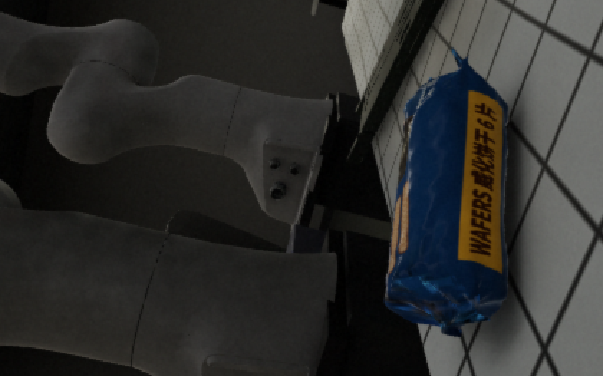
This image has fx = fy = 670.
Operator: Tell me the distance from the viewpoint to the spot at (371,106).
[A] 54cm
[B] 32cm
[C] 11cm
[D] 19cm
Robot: A
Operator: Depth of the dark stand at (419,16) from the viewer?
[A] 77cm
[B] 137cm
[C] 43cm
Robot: C
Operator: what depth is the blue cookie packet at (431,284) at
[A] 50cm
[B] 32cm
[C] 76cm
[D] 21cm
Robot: D
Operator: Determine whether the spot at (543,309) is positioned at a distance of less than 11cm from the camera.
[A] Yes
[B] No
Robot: B
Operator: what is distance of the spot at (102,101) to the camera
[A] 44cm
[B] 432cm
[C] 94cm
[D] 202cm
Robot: C
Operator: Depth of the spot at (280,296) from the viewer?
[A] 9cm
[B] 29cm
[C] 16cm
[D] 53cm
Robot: D
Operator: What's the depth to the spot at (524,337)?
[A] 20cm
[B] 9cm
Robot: A
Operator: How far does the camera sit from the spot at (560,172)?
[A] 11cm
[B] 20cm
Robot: B
